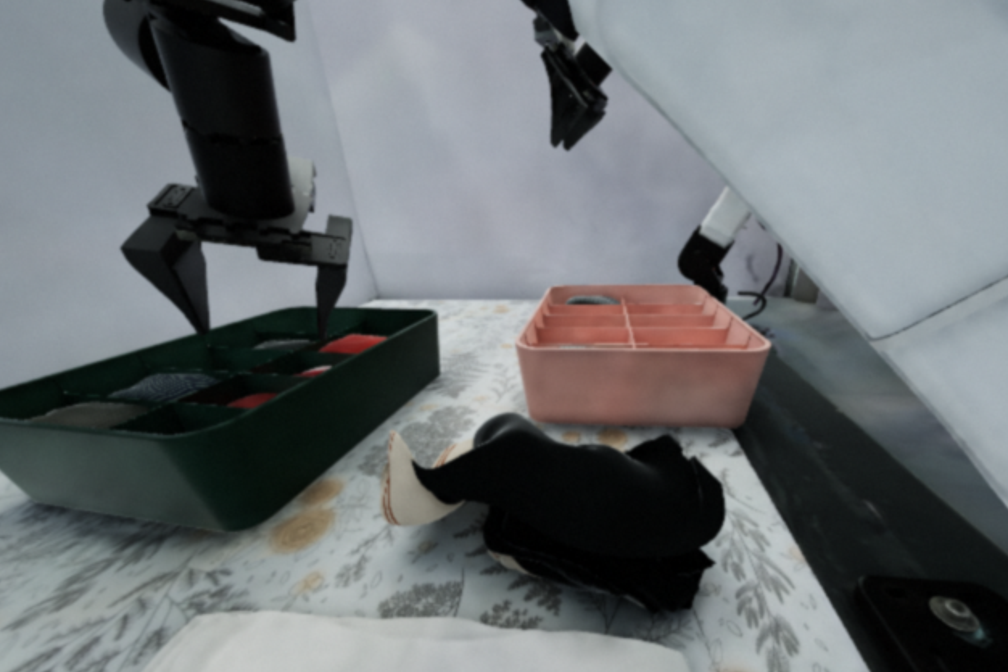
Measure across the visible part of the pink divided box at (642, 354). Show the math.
True span ~ 22.2 cm
Edges: (516, 350), (766, 358)
Apparent span = sqrt((766 - 516)**2 + (358 - 350)**2) = 250 px
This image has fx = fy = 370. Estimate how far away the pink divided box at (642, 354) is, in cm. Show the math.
Depth = focal length * true span / apparent span = 370 * 22.2 / 250 = 32.9 cm
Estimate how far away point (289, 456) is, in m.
0.277
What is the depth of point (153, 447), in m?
0.220
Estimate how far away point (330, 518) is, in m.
0.273
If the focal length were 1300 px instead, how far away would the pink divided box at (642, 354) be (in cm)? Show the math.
Depth = focal length * true span / apparent span = 1300 * 22.2 / 250 = 115.4 cm
